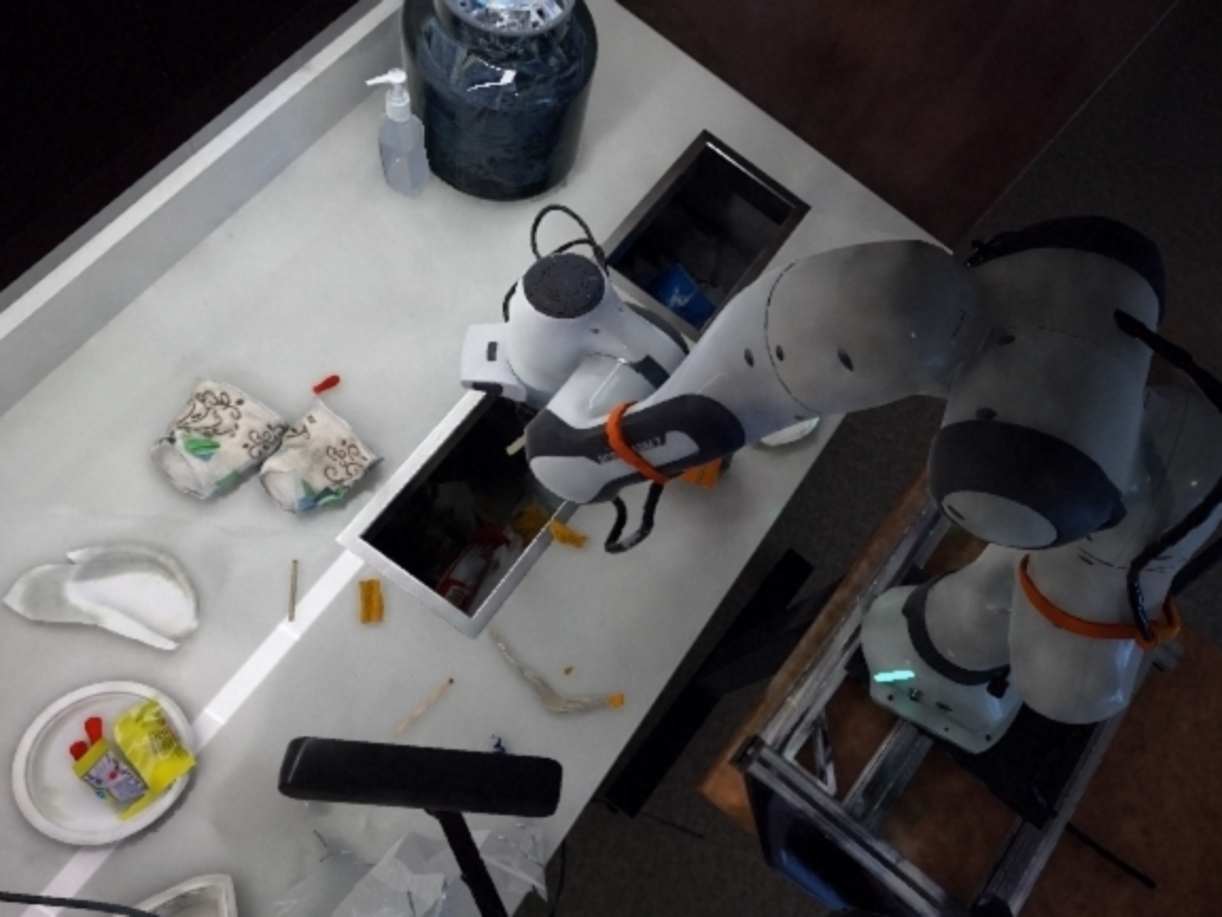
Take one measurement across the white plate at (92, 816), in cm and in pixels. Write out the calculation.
True span ~ 15.1 cm
Edge pixels: (68, 694), (137, 831)
Apparent span = sqrt((137 - 68)**2 + (831 - 694)**2) = 153 px
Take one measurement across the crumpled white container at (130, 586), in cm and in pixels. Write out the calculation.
True span ~ 8.5 cm
Edge pixels: (97, 625), (115, 543)
Apparent span = sqrt((115 - 97)**2 + (625 - 543)**2) = 84 px
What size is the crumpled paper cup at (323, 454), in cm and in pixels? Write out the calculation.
True span ~ 11.6 cm
Edge pixels: (276, 505), (349, 427)
Apparent span = sqrt((349 - 276)**2 + (505 - 427)**2) = 107 px
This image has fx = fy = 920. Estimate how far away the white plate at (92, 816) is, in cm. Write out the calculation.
Depth = focal length * true span / apparent span = 920 * 15.1 / 153 = 90.8 cm
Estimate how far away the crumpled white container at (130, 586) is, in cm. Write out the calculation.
Depth = focal length * true span / apparent span = 920 * 8.5 / 84 = 93.1 cm
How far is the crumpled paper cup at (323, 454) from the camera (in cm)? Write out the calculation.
Depth = focal length * true span / apparent span = 920 * 11.6 / 107 = 99.7 cm
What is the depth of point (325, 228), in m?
1.121
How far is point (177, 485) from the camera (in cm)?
98.3
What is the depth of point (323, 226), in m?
1.121
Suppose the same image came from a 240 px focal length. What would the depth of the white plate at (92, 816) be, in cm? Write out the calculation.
Depth = focal length * true span / apparent span = 240 * 15.1 / 153 = 23.7 cm
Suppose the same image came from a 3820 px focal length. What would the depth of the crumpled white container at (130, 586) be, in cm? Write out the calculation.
Depth = focal length * true span / apparent span = 3820 * 8.5 / 84 = 386.5 cm
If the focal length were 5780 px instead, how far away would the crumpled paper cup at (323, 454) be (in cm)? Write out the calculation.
Depth = focal length * true span / apparent span = 5780 * 11.6 / 107 = 626.6 cm
